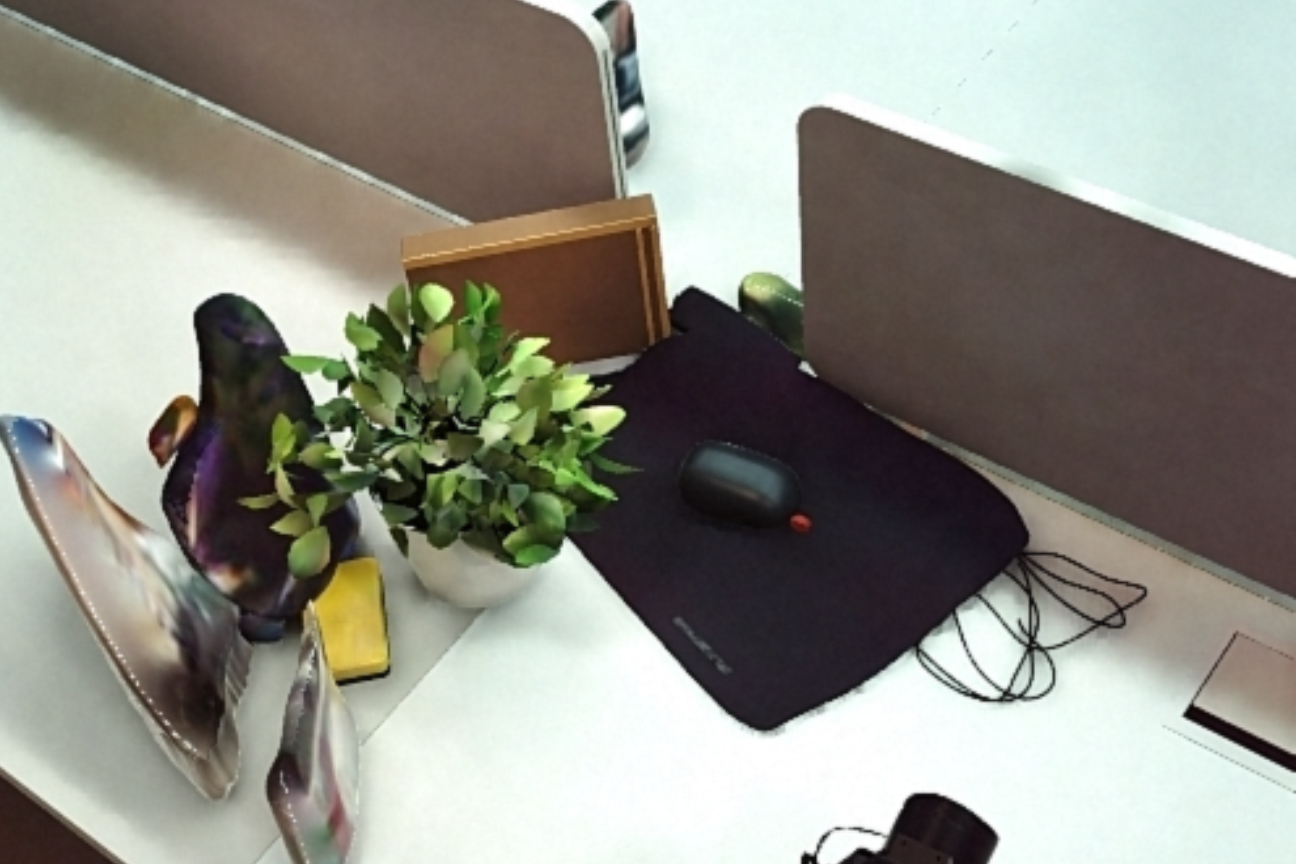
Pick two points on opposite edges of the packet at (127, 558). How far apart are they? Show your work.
Real span ≈ 32.3 cm
Edge pixels: (43, 419), (240, 746)
Span in the image = √((240 − 43)² + (746 − 419)²) = 382 px
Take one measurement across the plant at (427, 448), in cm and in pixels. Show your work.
Real span ≈ 27.0 cm
Edge pixels: (343, 330), (526, 586)
Span in the image = √((526 − 343)² + (586 − 330)²) = 315 px
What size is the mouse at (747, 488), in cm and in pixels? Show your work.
Real span ≈ 10.5 cm
Edge pixels: (680, 466), (798, 505)
Span in the image = √((798 − 680)² + (505 − 466)²) = 124 px
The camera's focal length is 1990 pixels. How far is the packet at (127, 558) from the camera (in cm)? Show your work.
Distance from the camera = focal length × real span / span in the image = 1990 × 32.3 / 382 = 168.3 cm
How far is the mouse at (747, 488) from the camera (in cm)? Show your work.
Distance from the camera = focal length × real span / span in the image = 1990 × 10.5 / 124 = 168.5 cm
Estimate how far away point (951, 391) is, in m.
1.657
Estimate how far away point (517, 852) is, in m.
1.525
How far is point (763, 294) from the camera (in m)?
1.832
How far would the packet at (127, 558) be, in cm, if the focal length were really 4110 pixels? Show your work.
Distance from the camera = focal length × real span / span in the image = 4110 × 32.3 / 382 = 347.5 cm
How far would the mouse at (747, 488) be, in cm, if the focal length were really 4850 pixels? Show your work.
Distance from the camera = focal length × real span / span in the image = 4850 × 10.5 / 124 = 410.7 cm
